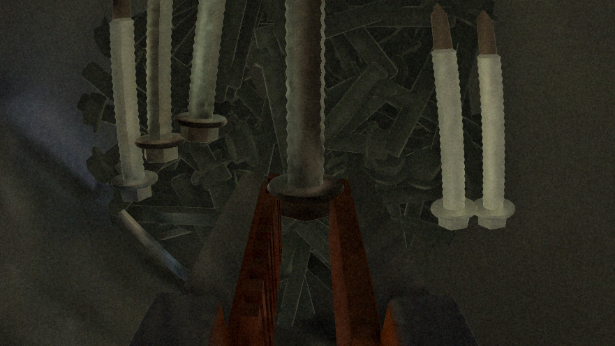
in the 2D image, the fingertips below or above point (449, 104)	Below.
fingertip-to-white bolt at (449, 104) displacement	1.3 in right / 0.7 in up / 0.8 in forward.
